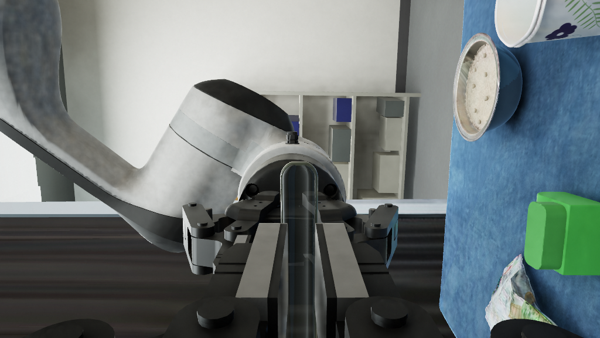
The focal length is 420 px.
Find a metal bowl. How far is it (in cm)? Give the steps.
Location: (500, 91)
Edges: (479, 139), (495, 43)
Size in the image = √((495 − 479)² + (139 − 43)²) = 97 px
Physical size ≈ 11.1 cm
Distance from the camera = focal length × physical size / size in the image = 420 × 11.1 / 97 = 48.1 cm
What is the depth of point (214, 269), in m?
0.173
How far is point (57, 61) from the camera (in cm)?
39.3
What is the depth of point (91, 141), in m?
0.404
